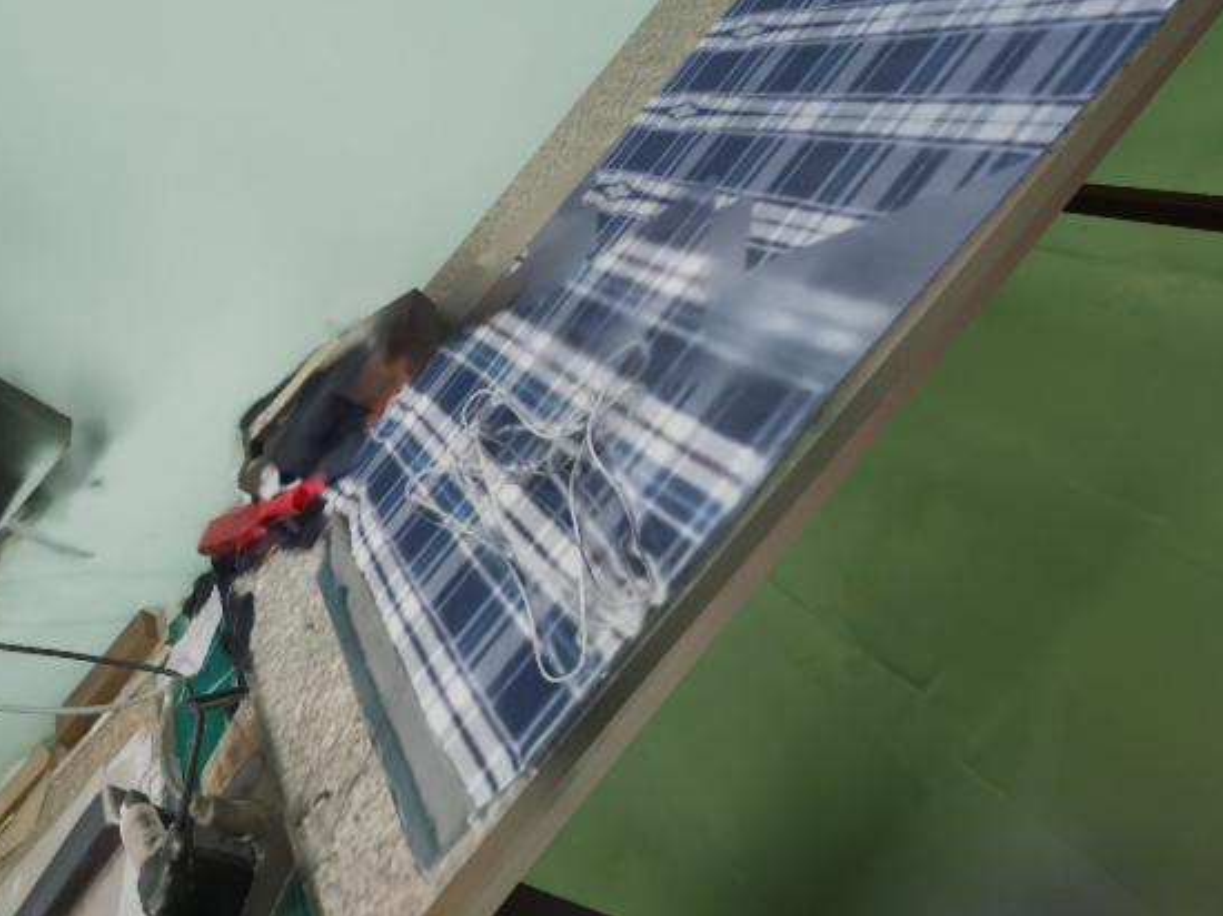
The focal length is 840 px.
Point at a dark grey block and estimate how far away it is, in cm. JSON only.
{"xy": [41, 912], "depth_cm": 93.4}
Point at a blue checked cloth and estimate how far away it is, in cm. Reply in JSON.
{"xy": [877, 170], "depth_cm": 73.4}
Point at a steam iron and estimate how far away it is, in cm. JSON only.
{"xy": [234, 861], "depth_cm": 73.2}
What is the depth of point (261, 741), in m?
0.925
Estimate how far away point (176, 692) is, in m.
1.147
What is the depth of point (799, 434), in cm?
62.7
